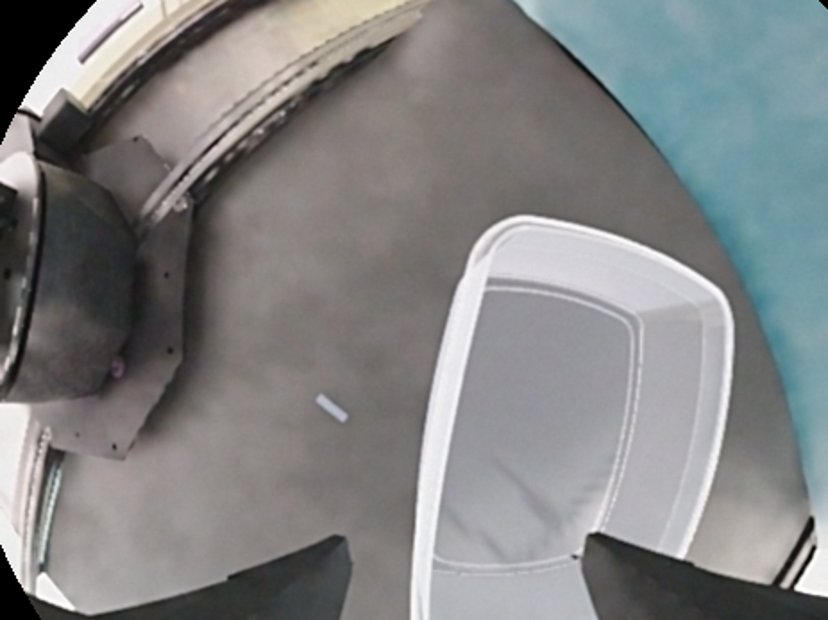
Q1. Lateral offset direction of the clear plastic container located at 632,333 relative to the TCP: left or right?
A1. Right, as far as I can tell.

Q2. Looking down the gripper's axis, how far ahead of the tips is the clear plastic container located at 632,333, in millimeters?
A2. Roughly 141 millimeters ahead of the tips.

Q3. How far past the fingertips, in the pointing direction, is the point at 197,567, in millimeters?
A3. The point at 197,567 is 93 millimeters ahead.

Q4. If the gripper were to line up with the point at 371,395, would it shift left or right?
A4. Left, I think.

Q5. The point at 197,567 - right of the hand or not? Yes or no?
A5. No.

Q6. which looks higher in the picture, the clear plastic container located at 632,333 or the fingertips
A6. In the picture, the clear plastic container located at 632,333 appears higher than the fingertips.

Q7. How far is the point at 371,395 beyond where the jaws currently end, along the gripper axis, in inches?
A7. 4.4 inches in the pointing direction.

